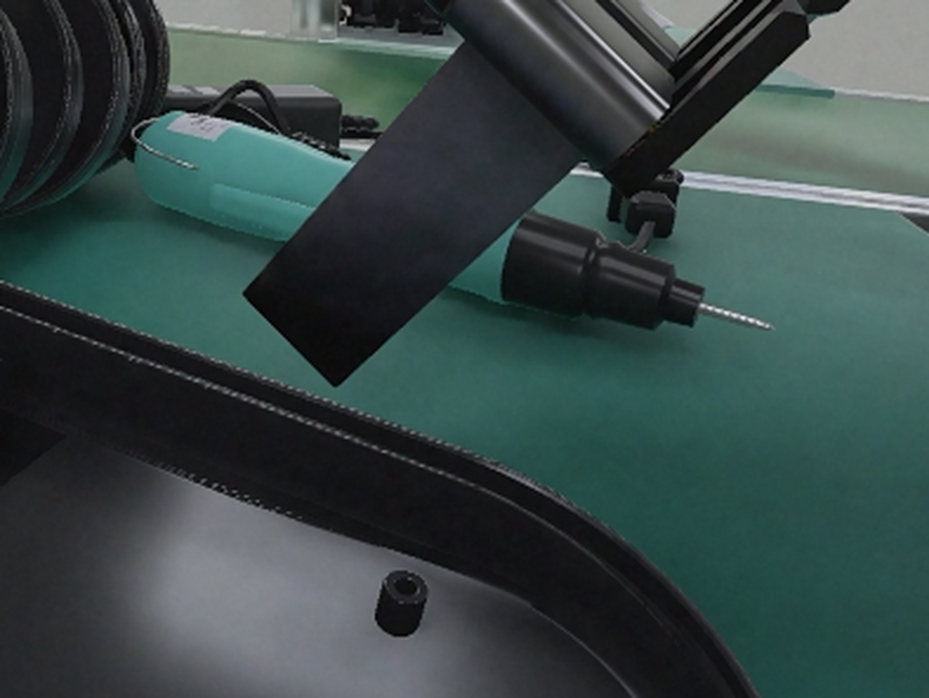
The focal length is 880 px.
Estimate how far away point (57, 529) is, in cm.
16.5
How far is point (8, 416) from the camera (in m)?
0.196
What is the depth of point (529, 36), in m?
0.098
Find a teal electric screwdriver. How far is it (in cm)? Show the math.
Location: (248, 161)
Edges: (219, 223), (249, 126)
Size in pixels = √((249 − 219)² + (223 − 126)²) = 102 px
Real size ≈ 4.1 cm
Depth = focal length × real size / size in pixels = 880 × 4.1 / 102 = 35.4 cm
